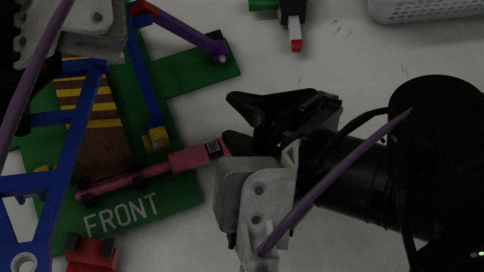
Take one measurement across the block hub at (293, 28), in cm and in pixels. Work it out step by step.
Real size ≈ 4.3 cm
Endpoints: (292, 15), (297, 52)
Apparent size = sqrt((297 - 292)^2 + (52 - 15)^2) = 37 px
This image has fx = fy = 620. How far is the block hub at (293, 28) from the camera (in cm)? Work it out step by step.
Depth = focal length * real size / apparent size = 620 * 4.3 / 37 = 72.1 cm
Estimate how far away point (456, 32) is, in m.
0.715
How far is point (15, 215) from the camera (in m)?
0.627
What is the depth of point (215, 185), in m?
0.388
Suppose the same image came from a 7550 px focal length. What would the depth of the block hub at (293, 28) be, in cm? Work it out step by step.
Depth = focal length * real size / apparent size = 7550 * 4.3 / 37 = 877.4 cm
